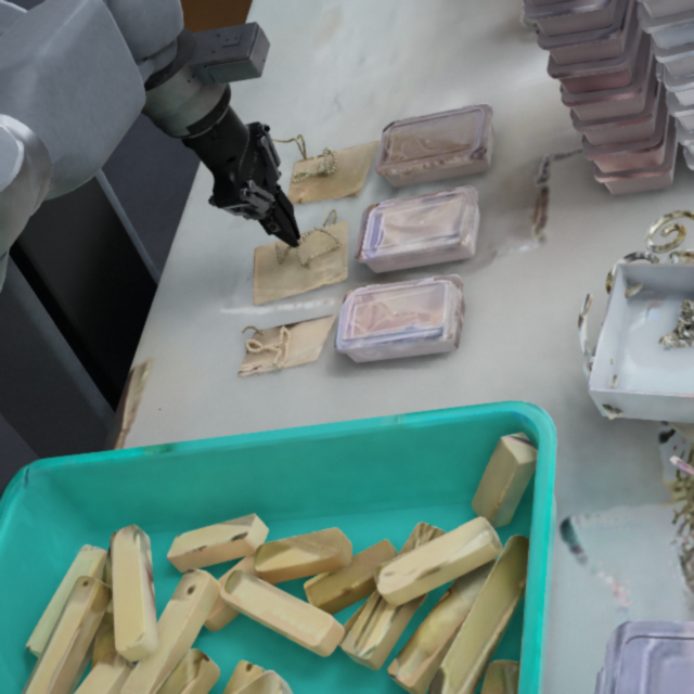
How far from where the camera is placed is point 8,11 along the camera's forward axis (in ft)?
4.321

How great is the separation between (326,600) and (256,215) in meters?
0.376

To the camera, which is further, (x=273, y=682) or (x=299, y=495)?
(x=299, y=495)

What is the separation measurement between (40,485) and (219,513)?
159mm

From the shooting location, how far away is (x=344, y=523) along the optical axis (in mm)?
1152

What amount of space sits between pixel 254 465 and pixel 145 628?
151 millimetres

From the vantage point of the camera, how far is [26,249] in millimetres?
1294

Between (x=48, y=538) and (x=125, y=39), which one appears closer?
(x=125, y=39)

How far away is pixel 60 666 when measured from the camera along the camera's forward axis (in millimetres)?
1121

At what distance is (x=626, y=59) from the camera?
1105 mm

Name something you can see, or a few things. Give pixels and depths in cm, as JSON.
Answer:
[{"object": "lidded box", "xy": [612, 130], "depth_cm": 117.7}, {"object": "beige block", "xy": [131, 562], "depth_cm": 114.5}, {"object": "tan pouch", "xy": [347, 180], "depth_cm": 141.0}]

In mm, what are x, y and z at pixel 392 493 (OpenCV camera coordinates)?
(35, 115, 1128)

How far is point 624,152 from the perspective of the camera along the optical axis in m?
1.185

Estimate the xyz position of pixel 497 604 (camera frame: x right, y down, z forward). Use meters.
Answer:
(0.105, 0.180, 1.005)

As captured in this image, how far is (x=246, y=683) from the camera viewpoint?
107.6cm

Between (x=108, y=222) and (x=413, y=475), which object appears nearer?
(x=413, y=475)

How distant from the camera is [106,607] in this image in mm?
1151

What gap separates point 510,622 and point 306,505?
21.0cm
